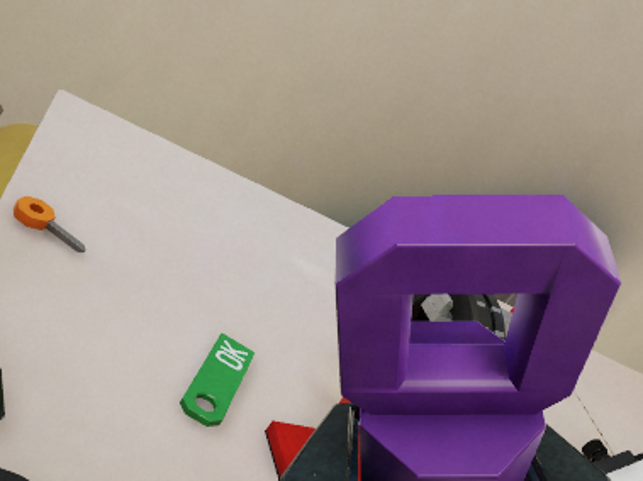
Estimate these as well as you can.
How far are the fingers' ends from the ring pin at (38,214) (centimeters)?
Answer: 40.5 centimeters
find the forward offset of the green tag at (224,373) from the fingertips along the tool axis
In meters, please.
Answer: 0.224 meters
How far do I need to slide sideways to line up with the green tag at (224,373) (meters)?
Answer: 0.090 meters to the left
